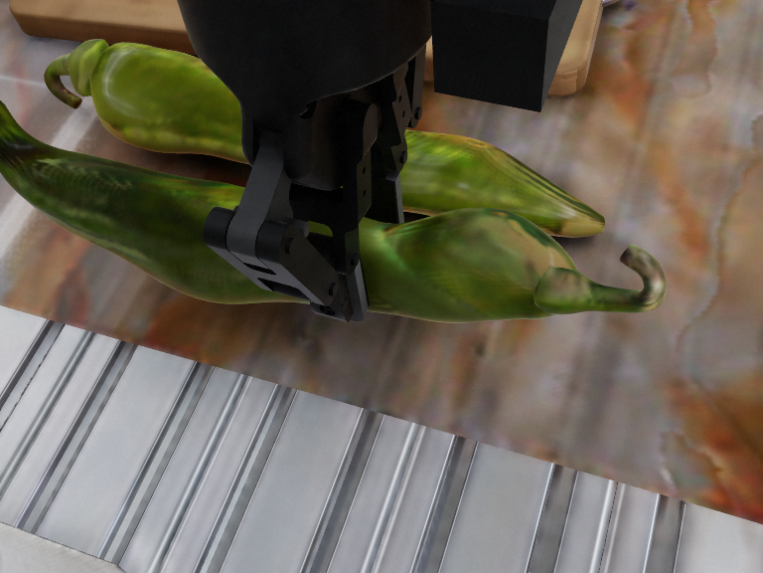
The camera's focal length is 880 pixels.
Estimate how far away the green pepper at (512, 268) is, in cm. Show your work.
True span: about 3.8 cm
Edge pixels: (510, 211), (515, 319)
Span in pixels = sqrt((515 - 510)^2 + (319 - 211)^2) = 108 px
Depth = focal length * true span / span in pixels = 880 * 3.8 / 108 = 31.0 cm
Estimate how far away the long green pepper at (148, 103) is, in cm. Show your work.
True span: about 5.2 cm
Edge pixels: (140, 148), (160, 48)
Span in pixels = sqrt((160 - 140)^2 + (148 - 48)^2) = 102 px
Depth = focal length * true span / span in pixels = 880 * 5.2 / 102 = 44.9 cm
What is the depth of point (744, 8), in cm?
45.8
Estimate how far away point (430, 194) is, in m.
0.387
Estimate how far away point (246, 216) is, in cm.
24.8
